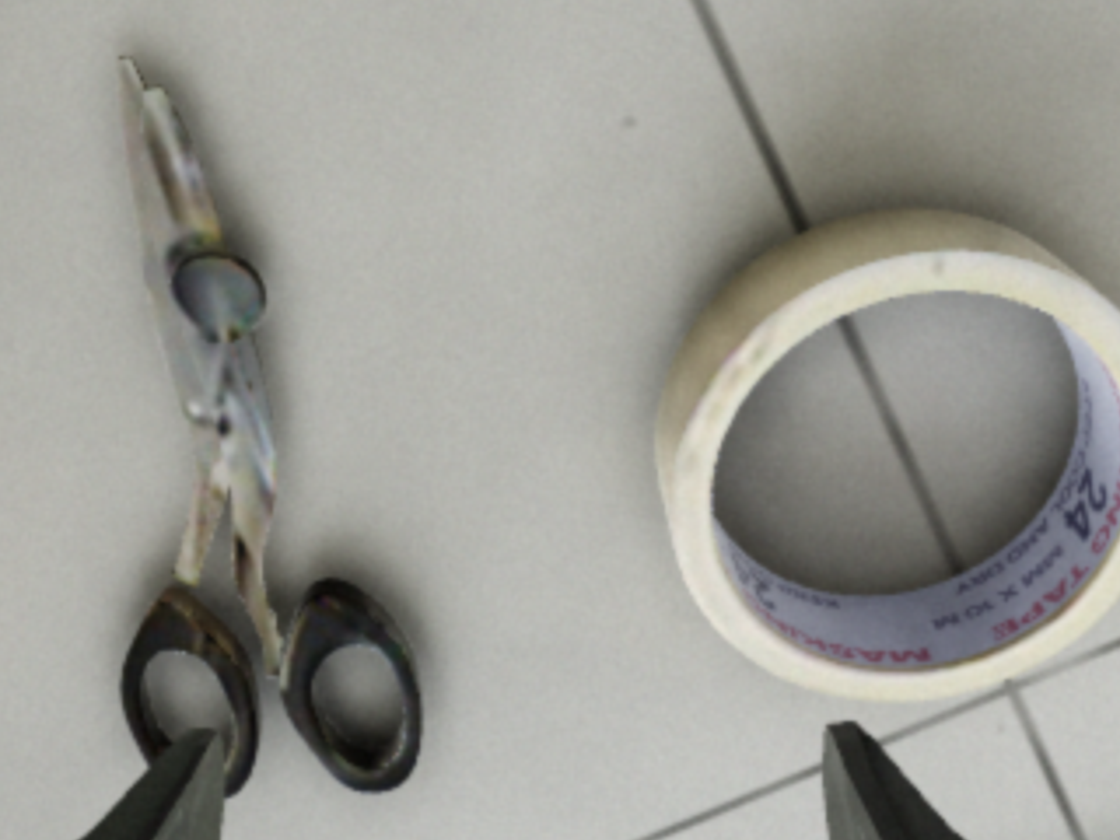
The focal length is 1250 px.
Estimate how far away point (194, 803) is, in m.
0.17
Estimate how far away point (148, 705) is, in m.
0.26
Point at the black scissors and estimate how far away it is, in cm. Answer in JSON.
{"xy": [162, 183], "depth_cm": 22.0}
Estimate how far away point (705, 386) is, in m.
0.21
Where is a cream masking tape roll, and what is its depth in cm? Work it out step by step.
Location: (1114, 421)
Opposite edges: (728, 637), (1084, 280)
Span in the image = sqrt((1084 - 728)^2 + (637 - 280)^2) = 504 px
Physical span ≈ 9.0 cm
Distance from the camera = focal length * physical span / span in the image = 1250 * 9.0 / 504 = 22.3 cm
